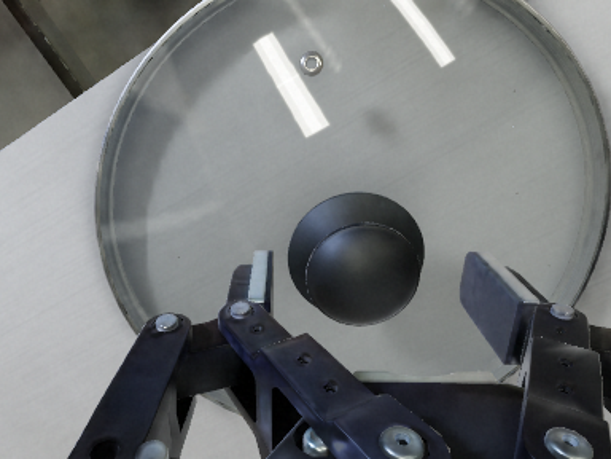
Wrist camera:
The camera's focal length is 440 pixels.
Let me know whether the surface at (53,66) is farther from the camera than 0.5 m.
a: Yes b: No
a
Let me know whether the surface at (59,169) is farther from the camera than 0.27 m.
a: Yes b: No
b
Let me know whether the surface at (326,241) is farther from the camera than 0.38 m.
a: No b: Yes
a
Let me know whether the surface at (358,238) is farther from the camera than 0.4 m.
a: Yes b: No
b
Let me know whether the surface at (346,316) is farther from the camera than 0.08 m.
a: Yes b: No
a
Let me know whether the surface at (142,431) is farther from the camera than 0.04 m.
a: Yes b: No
a
